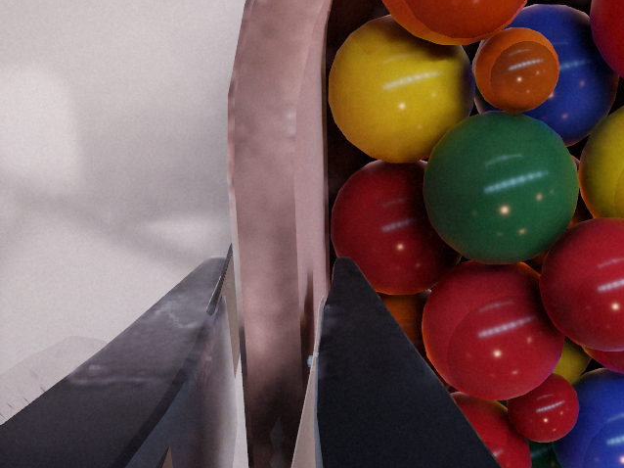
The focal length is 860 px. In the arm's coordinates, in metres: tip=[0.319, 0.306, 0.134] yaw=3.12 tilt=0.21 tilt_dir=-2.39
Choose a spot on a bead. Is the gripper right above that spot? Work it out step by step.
Bead: at (588, 279)
Where the gripper would land: (262, 105)
Gap right in the image ≈ 0.031 m
Gap up in the image ≈ 0.000 m
Image right, in the arm's axes = (cos(yaw), sin(yaw)) = (cos(3.12), sin(3.12)) = (-1.000, 0.022)
Image up, in the arm's axes = (-sin(yaw), cos(yaw)) = (-0.022, -1.000)
Move = gap right · image right + gap up · image up = 0.031 · (-1.000, 0.022) + 0.000 · (-0.022, -1.000) = (-0.031, 0.001) m
Goal = tip + move = (0.319, 0.306) + (-0.031, 0.001) = (0.288, 0.307) m
Length of the move = √((-0.031)² + 0.001²) = 0.031 m
Lined up (within 0.02 m)? 0.031 ≥ 0.02, so no
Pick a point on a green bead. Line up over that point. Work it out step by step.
Green bead: at (478, 165)
Where the gripper would land: (262, 105)
Gap right in the image ≈ 0.021 m
Gap up in the image ≈ 0.010 m (as if seen from straight overhead; perspective puts the point's pixel below the landing spot)
Image right, in the arm's axes = (cos(yaw), sin(yaw)) = (cos(3.12), sin(3.12)) = (-1.000, 0.022)
Image up, in the arm's axes = (-sin(yaw), cos(yaw)) = (-0.022, -1.000)
Move = gap right · image right + gap up · image up = 0.021 · (-1.000, 0.022) + 0.010 · (-0.022, -1.000) = (-0.021, -0.010) m
Goal = tip + move = (0.319, 0.306) + (-0.021, -0.010) = (0.298, 0.296) m
Length of the move = √((-0.021)² + (-0.010)²) = 0.023 m
Lined up to begin with (within 0.02 m)? 0.023 ≥ 0.02, so no
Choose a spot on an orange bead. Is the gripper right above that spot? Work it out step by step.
Orange bead: at (509, 66)
Where the gripper would land: (262, 105)
Gap right in the image ≈ 0.025 m
Gap up in the image ≈ 0.020 m
Image right, in the arm's axes = (cos(yaw), sin(yaw)) = (cos(3.12), sin(3.12)) = (-1.000, 0.022)
Image up, in the arm's axes = (-sin(yaw), cos(yaw)) = (-0.022, -1.000)
Move = gap right · image right + gap up · image up = 0.025 · (-1.000, 0.022) + 0.020 · (-0.022, -1.000) = (-0.025, -0.019) m
Goal = tip + move = (0.319, 0.306) + (-0.025, -0.019) = (0.294, 0.287) m
Length of the move = √((-0.025)² + (-0.019)²) = 0.031 m
Lined up (within 0.02 m)? 0.031 ≥ 0.02, so no
